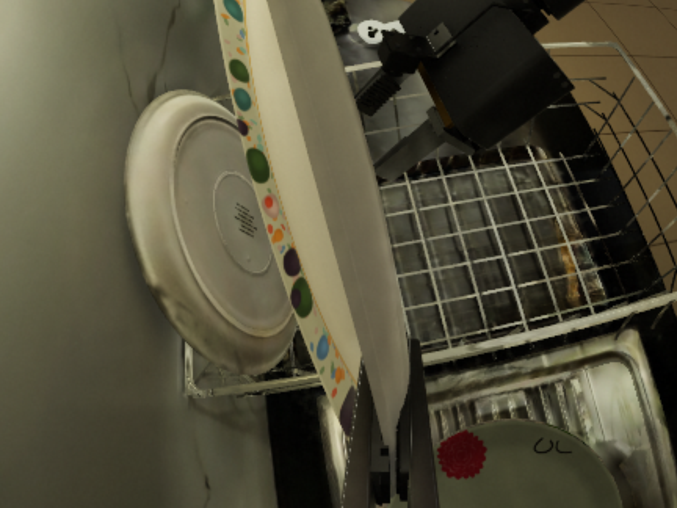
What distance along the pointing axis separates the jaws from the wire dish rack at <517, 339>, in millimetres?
136 millimetres

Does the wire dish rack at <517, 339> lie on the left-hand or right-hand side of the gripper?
right

